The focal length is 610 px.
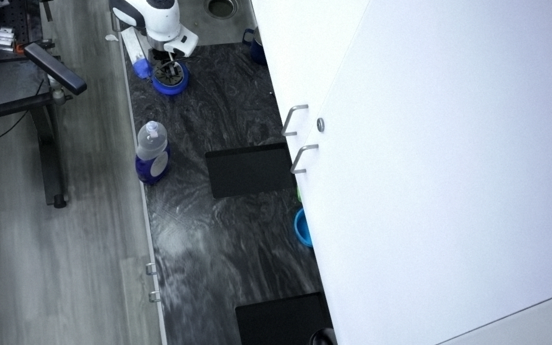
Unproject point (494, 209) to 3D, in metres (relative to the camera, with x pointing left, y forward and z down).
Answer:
(-0.206, 0.582, 0.035)

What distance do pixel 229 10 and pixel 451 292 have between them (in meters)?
1.698

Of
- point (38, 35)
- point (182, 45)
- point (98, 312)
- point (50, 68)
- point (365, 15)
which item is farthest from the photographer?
point (98, 312)

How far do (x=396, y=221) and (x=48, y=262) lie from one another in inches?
76.18

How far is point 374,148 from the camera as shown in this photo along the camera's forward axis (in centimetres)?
83.6

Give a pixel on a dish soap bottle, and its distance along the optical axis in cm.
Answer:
(155, 148), 148.3 cm

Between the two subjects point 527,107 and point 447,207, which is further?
point 447,207

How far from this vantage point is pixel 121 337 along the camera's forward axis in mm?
2326

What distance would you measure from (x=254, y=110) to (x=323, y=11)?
87.2 centimetres

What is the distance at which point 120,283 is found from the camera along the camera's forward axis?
2410 millimetres

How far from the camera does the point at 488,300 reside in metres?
0.613

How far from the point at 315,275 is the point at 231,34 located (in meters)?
0.918

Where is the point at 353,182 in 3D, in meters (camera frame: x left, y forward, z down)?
(-0.117, 0.927, 0.014)

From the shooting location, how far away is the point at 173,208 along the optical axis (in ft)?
5.415

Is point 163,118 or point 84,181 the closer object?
point 163,118

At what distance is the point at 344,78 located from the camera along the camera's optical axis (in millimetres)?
910

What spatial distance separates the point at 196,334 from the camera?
1524mm

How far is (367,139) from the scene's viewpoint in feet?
2.812
